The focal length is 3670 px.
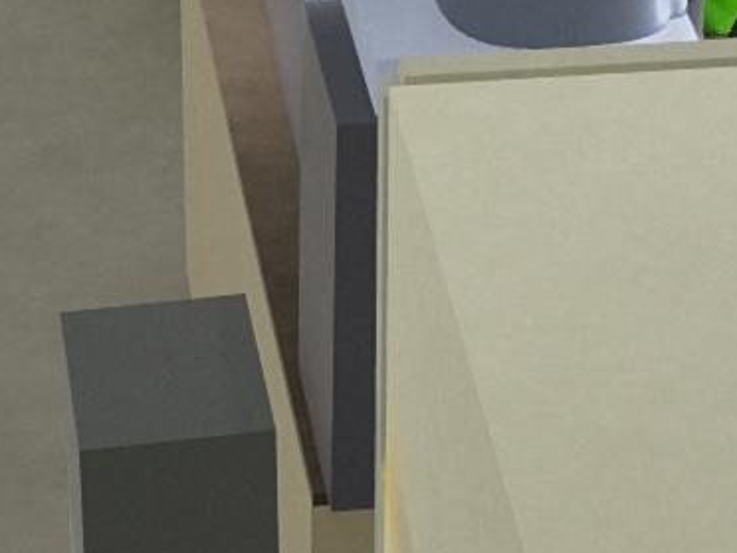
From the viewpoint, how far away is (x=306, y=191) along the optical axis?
128.21 inches

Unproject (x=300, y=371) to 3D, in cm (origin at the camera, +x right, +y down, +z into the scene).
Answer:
(-6.3, 8.7, 337.1)

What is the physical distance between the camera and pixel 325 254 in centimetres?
313.3

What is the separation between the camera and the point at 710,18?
4.375 m

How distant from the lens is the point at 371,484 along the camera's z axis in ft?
10.423

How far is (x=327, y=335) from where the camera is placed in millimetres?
3146

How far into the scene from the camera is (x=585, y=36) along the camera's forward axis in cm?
300.6

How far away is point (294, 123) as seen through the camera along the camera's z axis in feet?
12.285

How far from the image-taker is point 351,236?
306.6 cm

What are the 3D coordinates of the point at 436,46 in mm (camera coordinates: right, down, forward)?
(56, -189, 3010)

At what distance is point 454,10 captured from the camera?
3031 millimetres

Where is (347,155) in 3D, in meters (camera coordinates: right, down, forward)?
(-0.017, -0.100, 3.032)
